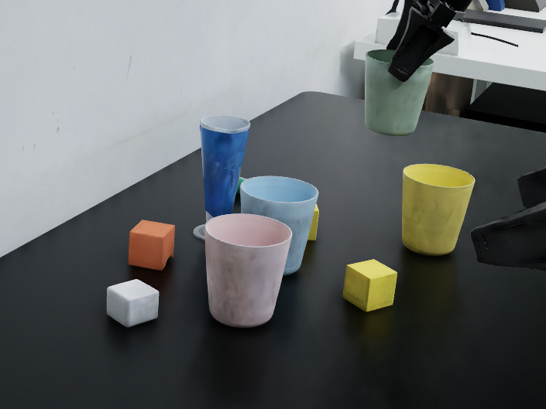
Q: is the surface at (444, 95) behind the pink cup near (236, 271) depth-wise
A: yes
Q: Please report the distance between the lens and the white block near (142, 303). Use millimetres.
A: About 861 mm from the camera.
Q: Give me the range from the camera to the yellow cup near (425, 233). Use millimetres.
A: That's 1056 mm.
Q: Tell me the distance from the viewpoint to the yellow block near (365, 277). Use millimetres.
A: It's roughly 922 mm from the lens.
